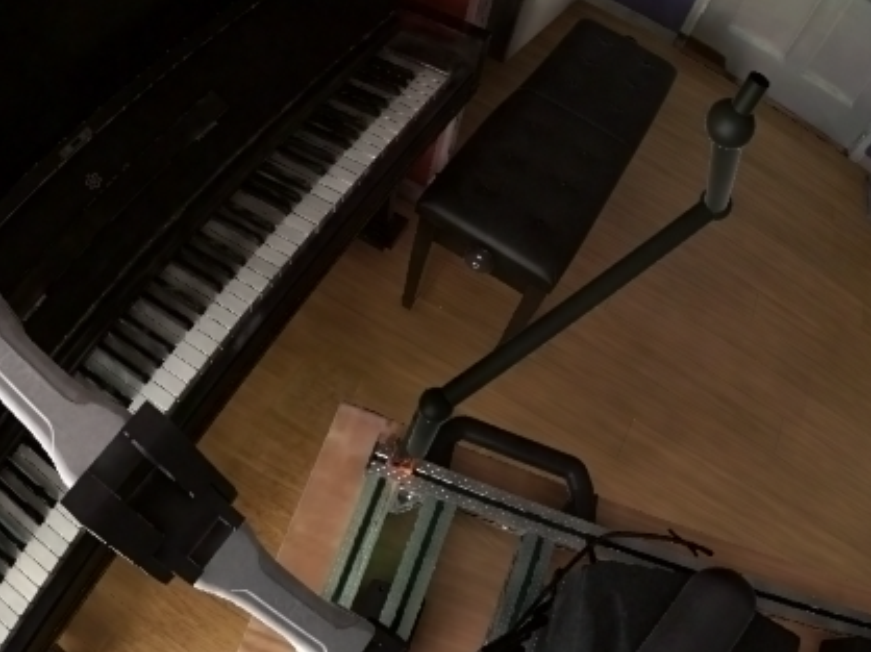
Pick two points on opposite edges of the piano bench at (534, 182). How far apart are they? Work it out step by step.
Actual size ≈ 34.4 cm
Opposite edges: (466, 140), (595, 220)
Size in the image = √((595 − 466)² + (220 − 140)²) = 152 px
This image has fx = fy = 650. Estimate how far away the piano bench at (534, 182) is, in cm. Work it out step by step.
Distance = focal length × actual size / size in the image = 650 × 34.4 / 152 = 147.1 cm
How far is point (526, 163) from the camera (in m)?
1.42
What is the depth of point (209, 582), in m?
0.44
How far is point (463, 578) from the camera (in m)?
0.75
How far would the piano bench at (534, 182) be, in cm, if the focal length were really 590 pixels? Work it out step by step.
Distance = focal length × actual size / size in the image = 590 × 34.4 / 152 = 133.5 cm
